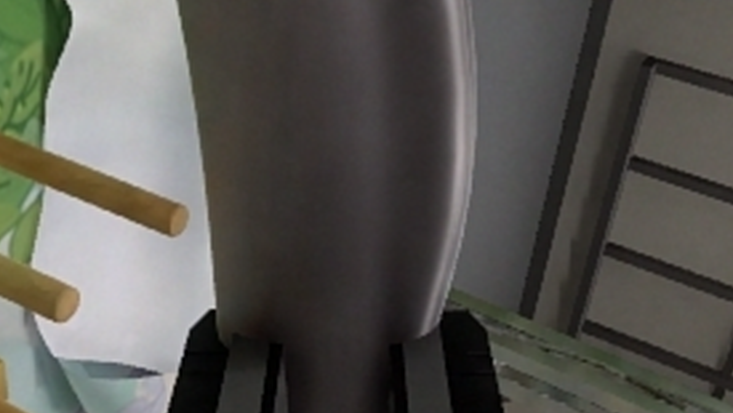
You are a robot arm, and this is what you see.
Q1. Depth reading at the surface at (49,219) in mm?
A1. 401 mm

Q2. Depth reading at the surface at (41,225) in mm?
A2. 398 mm

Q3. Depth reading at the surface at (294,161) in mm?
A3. 115 mm

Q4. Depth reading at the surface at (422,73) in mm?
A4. 109 mm

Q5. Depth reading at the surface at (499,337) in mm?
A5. 515 mm

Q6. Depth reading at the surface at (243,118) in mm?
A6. 113 mm

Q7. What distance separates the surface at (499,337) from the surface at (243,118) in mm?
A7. 416 mm

